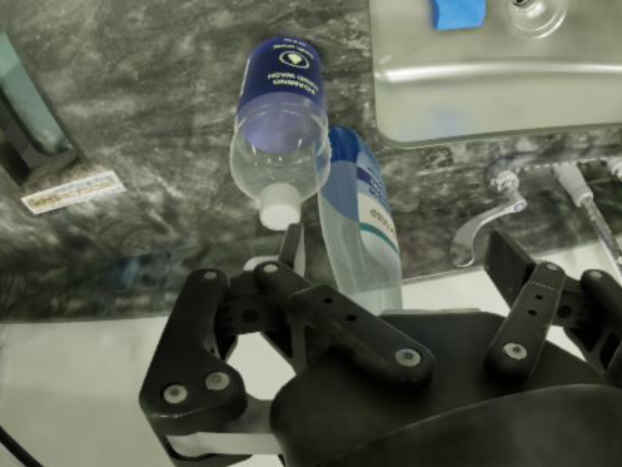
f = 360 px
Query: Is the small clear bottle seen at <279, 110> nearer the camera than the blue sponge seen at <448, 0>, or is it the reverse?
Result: small clear bottle
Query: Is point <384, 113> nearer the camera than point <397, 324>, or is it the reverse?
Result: point <397, 324>
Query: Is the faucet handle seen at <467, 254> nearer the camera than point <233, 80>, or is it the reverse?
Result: point <233, 80>
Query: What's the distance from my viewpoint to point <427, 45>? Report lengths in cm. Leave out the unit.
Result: 42.7
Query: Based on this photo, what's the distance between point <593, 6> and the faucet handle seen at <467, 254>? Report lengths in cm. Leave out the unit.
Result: 43.5
